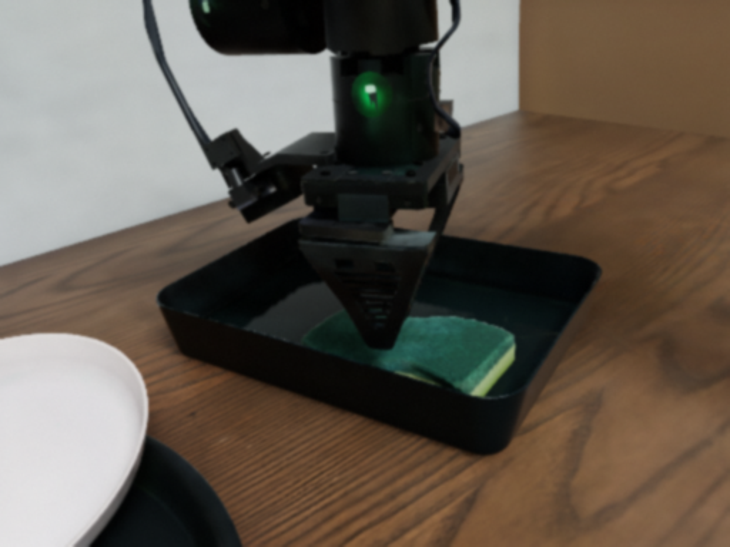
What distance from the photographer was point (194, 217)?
2.395ft

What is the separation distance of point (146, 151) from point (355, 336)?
422 mm

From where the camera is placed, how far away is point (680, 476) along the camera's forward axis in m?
0.317

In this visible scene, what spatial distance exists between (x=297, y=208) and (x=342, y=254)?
1.378ft

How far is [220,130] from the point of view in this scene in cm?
75.6

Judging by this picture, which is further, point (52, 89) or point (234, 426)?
point (52, 89)

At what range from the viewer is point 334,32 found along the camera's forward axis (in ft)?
1.012

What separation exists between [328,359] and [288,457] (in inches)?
2.27

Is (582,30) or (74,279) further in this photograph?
(582,30)

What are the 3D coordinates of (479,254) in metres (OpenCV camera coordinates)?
(0.088, -0.015, 0.492)

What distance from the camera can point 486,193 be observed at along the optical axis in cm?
72.6

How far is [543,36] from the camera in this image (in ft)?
3.346

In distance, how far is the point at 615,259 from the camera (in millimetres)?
543

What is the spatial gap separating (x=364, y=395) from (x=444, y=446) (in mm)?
52

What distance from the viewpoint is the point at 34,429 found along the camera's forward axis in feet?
1.147

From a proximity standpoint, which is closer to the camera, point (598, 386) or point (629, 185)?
point (598, 386)

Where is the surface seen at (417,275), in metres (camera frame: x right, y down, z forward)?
(0.026, 0.001, 0.316)

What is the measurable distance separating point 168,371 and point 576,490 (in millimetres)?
273

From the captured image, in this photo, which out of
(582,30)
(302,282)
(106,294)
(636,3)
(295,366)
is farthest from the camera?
(582,30)

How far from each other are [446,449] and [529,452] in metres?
0.044

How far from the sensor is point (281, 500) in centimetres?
32.3

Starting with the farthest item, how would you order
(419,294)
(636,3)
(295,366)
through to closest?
1. (636,3)
2. (419,294)
3. (295,366)

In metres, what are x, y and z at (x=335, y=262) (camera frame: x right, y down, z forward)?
(-0.015, -0.005, 0.325)
